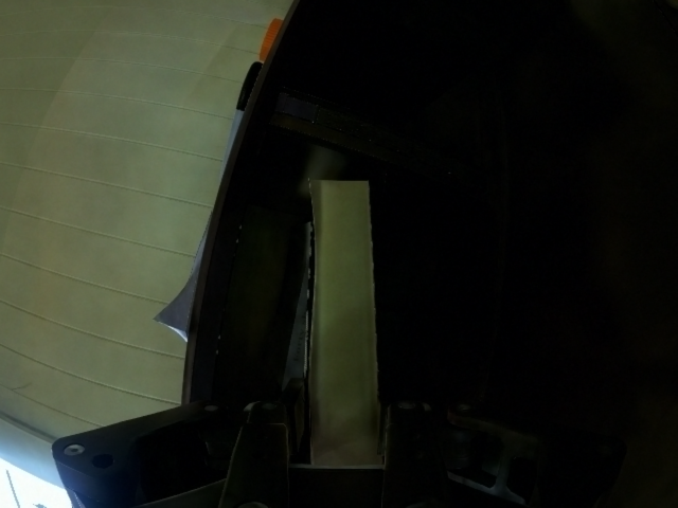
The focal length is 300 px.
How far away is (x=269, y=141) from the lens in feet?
0.76

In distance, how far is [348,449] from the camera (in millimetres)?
94

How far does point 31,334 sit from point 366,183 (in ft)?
1.97

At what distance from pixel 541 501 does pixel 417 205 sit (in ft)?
1.00

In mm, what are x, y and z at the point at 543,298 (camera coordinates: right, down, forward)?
(169, 37, 207)

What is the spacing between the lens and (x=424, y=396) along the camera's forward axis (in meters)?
0.31

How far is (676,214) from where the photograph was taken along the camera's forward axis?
0.345 feet

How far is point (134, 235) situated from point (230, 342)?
23.2cm

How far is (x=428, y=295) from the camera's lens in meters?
0.36

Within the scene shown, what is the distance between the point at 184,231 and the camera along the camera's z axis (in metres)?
0.44

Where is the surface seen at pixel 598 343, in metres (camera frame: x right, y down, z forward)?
(0.182, 0.063, 0.151)

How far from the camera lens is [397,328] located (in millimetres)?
403

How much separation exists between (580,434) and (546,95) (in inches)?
12.09

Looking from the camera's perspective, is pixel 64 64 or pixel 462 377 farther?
pixel 64 64

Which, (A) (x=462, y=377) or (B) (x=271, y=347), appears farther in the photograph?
(B) (x=271, y=347)

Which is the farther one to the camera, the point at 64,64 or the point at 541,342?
the point at 64,64

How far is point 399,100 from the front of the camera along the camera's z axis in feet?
1.43

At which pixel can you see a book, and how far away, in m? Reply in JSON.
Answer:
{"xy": [354, 356], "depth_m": 0.113}
